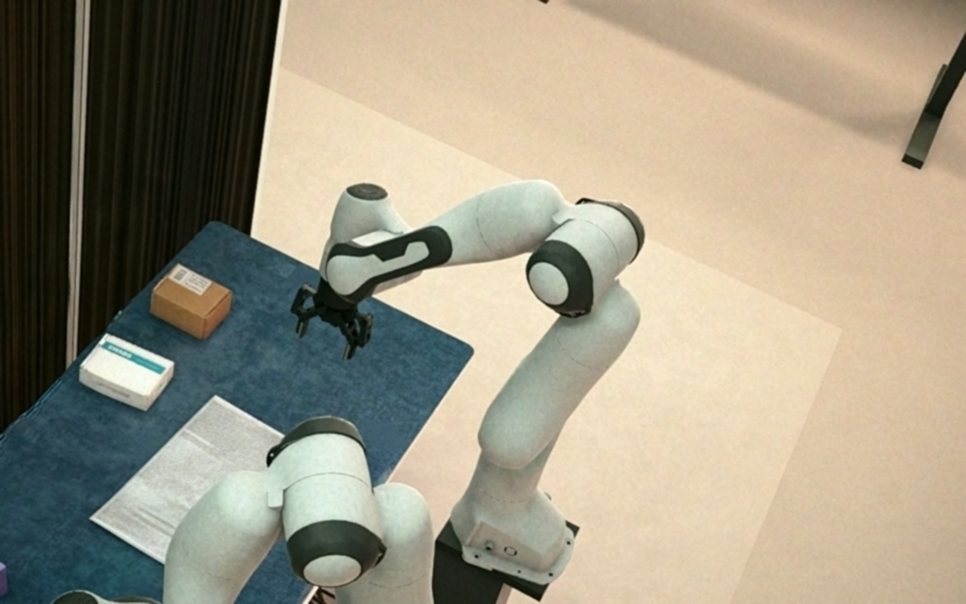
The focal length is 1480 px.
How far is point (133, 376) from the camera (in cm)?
266.4
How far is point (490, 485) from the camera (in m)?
2.48
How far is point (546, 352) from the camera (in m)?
2.26
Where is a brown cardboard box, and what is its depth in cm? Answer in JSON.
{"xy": [183, 300], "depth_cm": 279.0}
